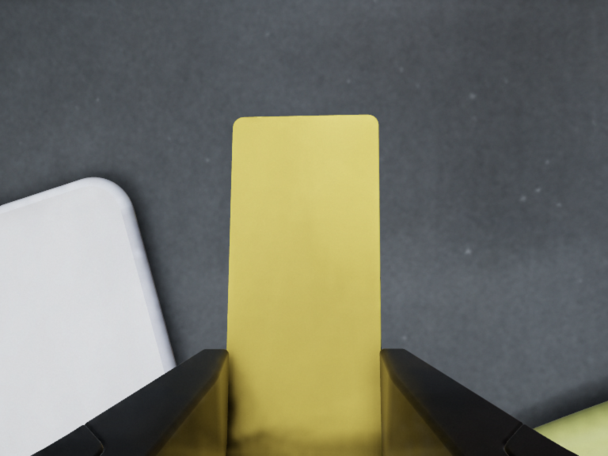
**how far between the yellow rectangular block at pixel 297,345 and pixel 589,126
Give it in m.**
Approx. 0.145 m.

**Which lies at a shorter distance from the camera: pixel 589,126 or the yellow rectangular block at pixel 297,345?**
The yellow rectangular block at pixel 297,345.

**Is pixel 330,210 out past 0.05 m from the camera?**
Yes.

